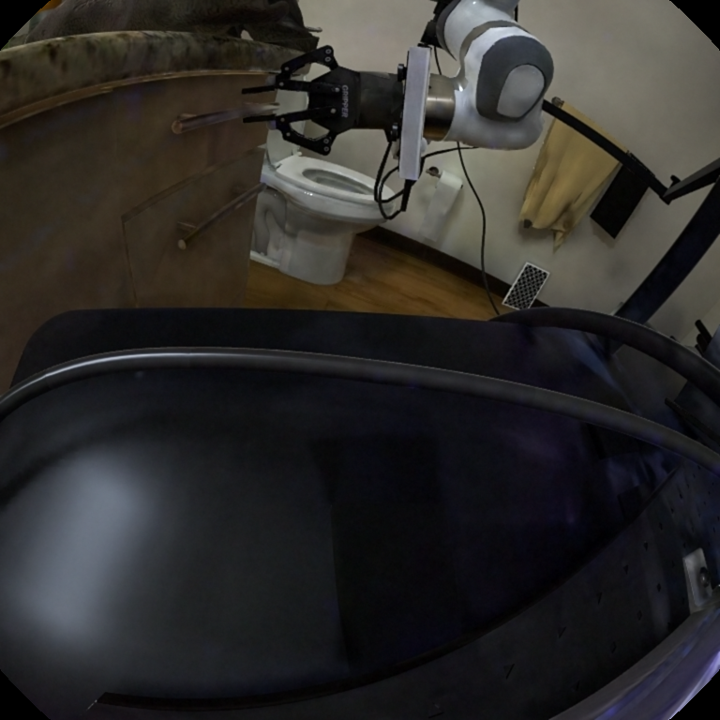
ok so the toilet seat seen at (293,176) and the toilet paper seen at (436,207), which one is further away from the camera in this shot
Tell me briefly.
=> The toilet paper, it's more distant.
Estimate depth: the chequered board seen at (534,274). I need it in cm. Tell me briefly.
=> Maybe 159.4 centimetres.
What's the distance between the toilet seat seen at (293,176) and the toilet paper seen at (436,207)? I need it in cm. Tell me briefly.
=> It's about 72.2 centimetres.
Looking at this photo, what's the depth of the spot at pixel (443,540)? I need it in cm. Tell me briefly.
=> 9.2 centimetres from the camera.
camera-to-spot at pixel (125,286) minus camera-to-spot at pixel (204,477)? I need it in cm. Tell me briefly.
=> Around 17.0 centimetres deeper.
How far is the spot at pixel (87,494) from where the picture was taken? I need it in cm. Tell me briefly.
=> It's roughly 6.7 centimetres from the lens.
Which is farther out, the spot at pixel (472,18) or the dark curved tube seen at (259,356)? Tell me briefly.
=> The spot at pixel (472,18), by depth.
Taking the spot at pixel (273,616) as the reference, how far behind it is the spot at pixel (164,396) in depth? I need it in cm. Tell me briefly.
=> Estimated 3.0 centimetres.
